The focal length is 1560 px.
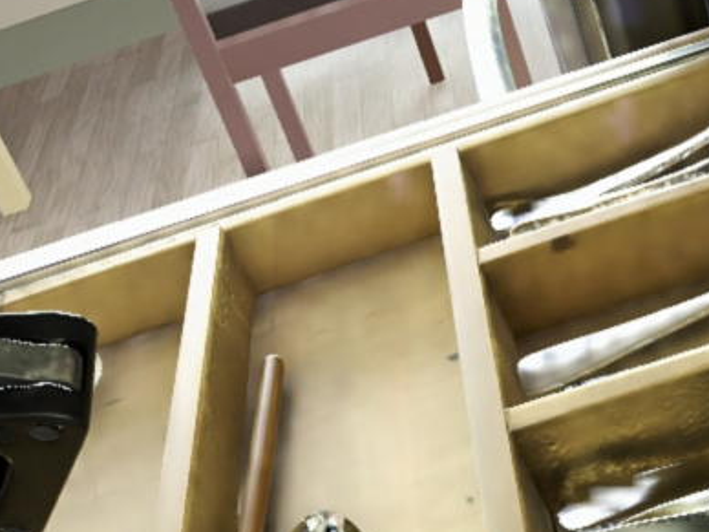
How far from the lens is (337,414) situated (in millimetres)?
531

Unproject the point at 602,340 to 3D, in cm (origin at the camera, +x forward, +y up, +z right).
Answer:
(50.1, -2.4, 8.0)

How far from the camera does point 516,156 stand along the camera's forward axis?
1.959 feet

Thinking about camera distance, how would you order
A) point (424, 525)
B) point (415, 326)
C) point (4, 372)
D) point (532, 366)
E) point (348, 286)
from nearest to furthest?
point (4, 372) < point (424, 525) < point (532, 366) < point (415, 326) < point (348, 286)

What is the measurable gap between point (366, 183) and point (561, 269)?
11.2 cm

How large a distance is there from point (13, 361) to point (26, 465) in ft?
0.081

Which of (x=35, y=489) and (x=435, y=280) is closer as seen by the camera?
(x=35, y=489)

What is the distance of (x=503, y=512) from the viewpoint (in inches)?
15.78

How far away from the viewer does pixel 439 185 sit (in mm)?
574

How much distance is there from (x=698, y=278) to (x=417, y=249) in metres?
0.129

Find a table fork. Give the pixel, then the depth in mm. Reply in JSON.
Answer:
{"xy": [508, 214], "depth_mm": 597}

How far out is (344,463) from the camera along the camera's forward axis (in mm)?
504

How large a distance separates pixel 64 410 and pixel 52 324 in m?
0.021

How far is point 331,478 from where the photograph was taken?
500mm

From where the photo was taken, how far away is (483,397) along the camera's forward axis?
1.470ft

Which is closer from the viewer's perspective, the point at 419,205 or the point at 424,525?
the point at 424,525

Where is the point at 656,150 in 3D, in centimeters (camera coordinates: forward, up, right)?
(59.7, 4.5, 11.7)

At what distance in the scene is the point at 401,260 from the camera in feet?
1.989
